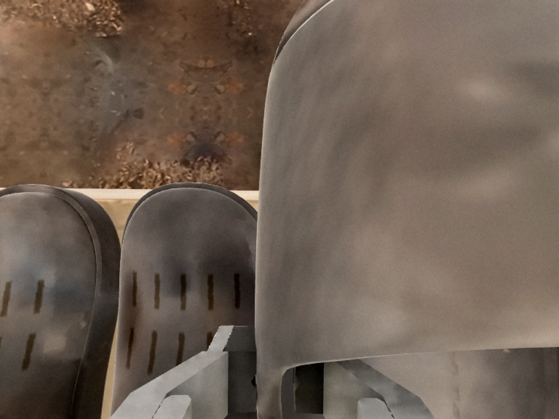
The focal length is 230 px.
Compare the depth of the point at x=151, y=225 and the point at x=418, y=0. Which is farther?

the point at x=151, y=225

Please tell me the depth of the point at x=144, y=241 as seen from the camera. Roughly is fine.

15 cm

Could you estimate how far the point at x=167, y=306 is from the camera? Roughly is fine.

14 cm

